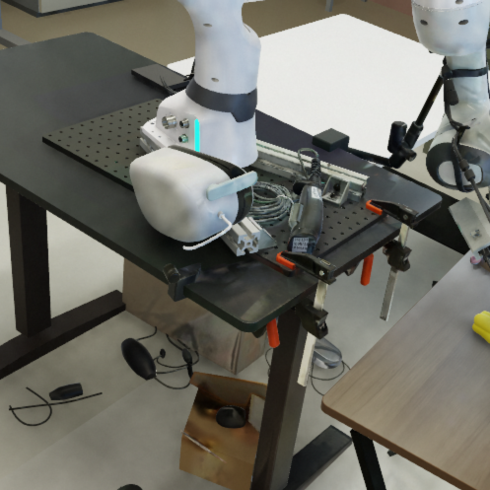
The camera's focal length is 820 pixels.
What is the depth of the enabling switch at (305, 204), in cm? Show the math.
Actual span ≈ 5.0 cm
Endpoints: (294, 203), (323, 207)
Span in the image = √((323 − 294)² + (207 − 203)²) = 29 px
Distance = focal length × actual span ÷ span in the image = 820 × 5.0 ÷ 29 = 141.4 cm
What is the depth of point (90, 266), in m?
2.518
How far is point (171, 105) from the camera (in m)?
1.470
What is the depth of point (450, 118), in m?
1.273
